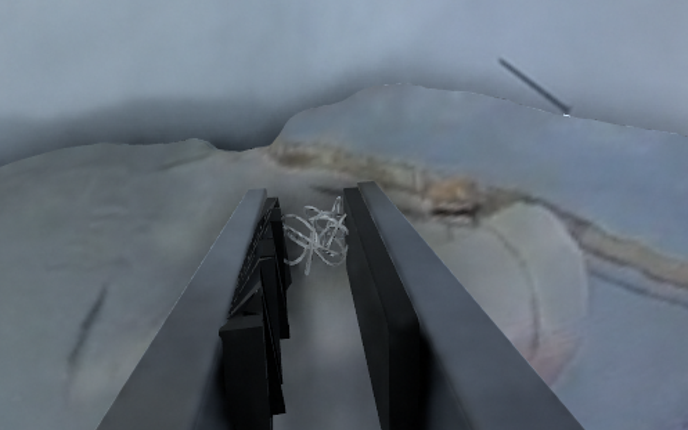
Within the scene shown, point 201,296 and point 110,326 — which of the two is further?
point 110,326

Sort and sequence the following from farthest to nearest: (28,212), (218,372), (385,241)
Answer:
(28,212) → (385,241) → (218,372)

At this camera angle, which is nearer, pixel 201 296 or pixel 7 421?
pixel 201 296

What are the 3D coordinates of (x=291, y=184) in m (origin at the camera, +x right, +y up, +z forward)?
(-0.011, 0.007, 0.087)

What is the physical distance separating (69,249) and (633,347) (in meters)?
0.126

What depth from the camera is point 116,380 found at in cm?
8.8

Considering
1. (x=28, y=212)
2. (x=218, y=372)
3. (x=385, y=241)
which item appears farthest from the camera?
(x=28, y=212)

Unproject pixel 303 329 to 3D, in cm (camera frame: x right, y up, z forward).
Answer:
(-0.9, -2.5, 9.0)

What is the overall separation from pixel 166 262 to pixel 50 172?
3.2 cm

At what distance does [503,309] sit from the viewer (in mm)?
93

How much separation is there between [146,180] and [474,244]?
0.073m

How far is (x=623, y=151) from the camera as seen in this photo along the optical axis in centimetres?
9.5

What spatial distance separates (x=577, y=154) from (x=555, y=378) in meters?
0.052

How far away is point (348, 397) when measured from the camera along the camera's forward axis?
0.303ft

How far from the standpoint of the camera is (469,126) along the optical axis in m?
0.091

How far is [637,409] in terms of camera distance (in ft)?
0.323

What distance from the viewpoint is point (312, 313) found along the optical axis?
9.0cm

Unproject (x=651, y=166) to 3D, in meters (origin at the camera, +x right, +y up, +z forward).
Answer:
(0.070, 0.011, 0.094)

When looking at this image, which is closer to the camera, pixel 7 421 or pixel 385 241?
pixel 385 241

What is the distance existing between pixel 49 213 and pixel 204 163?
0.033 metres

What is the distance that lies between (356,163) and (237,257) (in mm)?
42

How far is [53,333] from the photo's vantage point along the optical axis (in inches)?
3.36

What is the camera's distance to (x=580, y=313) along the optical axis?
3.72 inches
